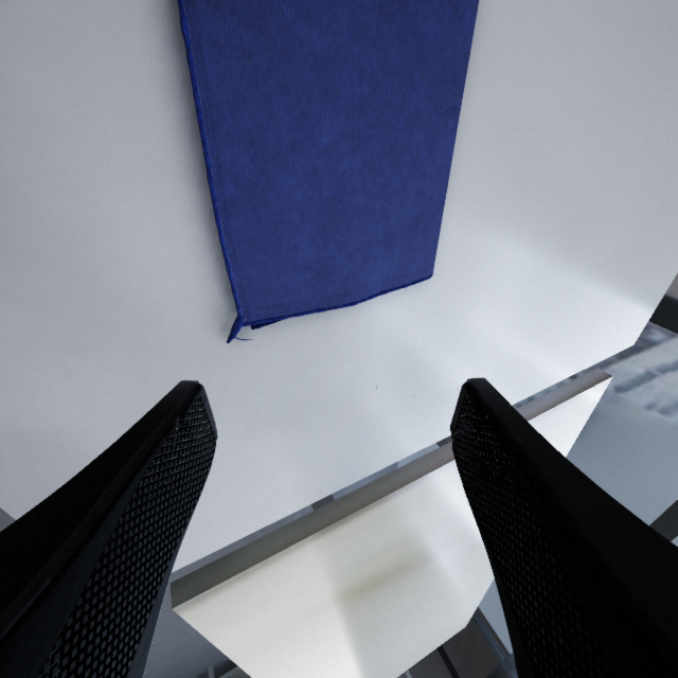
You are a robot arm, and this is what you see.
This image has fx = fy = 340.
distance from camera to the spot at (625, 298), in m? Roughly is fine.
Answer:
0.43 m
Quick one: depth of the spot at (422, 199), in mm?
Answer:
211 mm
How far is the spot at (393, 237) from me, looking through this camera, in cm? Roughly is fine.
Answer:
21 cm
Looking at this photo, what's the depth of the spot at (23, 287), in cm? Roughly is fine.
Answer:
15 cm
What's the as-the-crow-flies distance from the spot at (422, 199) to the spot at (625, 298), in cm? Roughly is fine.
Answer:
38 cm
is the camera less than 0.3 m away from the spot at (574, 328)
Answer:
No
